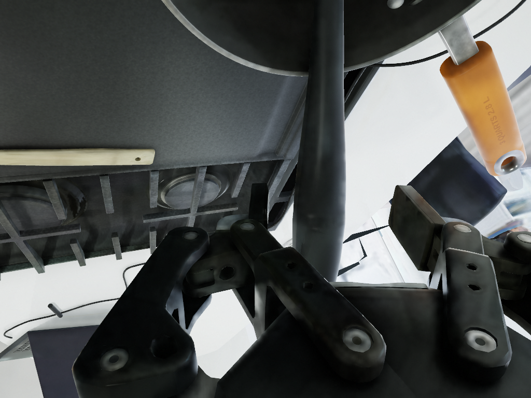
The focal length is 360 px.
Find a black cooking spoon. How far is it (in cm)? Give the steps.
Location: (325, 184)
Edges: (300, 140), (345, 141)
Size in the image = √((345 - 300)² + (141 - 140)²) = 45 px
Physical size ≈ 2.4 cm
Depth = focal length · physical size / size in the image = 360 · 2.4 / 45 = 19.2 cm
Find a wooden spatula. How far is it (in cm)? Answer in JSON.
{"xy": [144, 158], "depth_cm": 40.7}
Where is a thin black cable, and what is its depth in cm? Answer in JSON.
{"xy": [425, 59], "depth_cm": 35.0}
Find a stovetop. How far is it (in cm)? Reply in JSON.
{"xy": [13, 237], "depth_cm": 46.2}
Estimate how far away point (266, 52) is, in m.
0.18
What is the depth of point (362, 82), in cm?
42.6
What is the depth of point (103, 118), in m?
0.34
